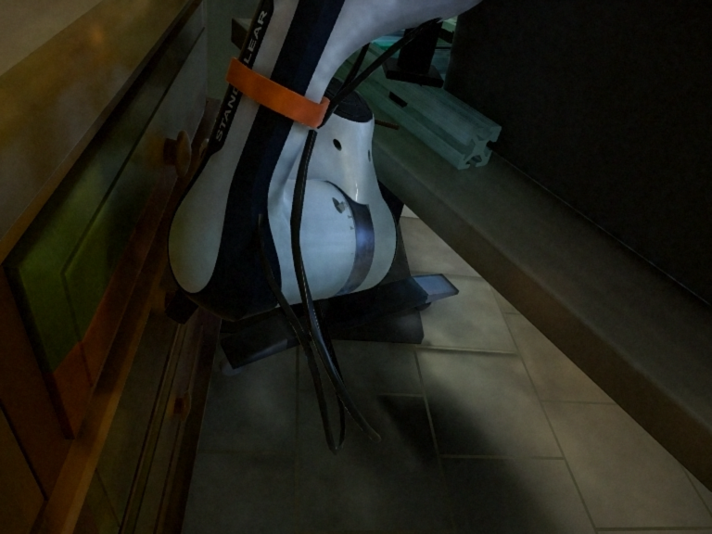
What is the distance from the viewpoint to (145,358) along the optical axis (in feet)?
1.706

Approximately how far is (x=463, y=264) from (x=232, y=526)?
1022 millimetres

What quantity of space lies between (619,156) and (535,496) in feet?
2.858

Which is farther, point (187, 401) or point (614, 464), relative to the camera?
point (614, 464)

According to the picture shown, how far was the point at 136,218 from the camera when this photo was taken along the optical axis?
39.7 cm

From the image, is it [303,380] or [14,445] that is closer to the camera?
[14,445]

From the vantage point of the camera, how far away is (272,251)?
0.305m

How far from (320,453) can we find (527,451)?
465 millimetres

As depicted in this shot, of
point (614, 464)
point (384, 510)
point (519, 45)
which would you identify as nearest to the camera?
point (519, 45)

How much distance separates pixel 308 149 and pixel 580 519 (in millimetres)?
1022

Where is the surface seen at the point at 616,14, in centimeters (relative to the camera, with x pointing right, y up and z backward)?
(17.5, 17.0, -32.5)

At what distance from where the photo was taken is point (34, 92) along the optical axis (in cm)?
14.3

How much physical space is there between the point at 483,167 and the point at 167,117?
0.305 meters

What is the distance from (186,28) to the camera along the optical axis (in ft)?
1.789

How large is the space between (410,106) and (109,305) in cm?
31.9

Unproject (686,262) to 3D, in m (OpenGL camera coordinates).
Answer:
(0.228, 0.003, -0.333)

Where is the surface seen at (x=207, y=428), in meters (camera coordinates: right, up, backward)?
(-0.298, -0.324, -0.969)

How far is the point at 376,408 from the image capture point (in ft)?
3.558

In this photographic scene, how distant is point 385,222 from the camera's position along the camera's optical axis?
1.249ft

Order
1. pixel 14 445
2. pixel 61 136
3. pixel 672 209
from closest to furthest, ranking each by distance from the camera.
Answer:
pixel 61 136
pixel 14 445
pixel 672 209

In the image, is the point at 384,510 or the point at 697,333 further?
the point at 384,510

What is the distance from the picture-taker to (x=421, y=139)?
450mm

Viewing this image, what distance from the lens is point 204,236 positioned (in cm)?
29.9
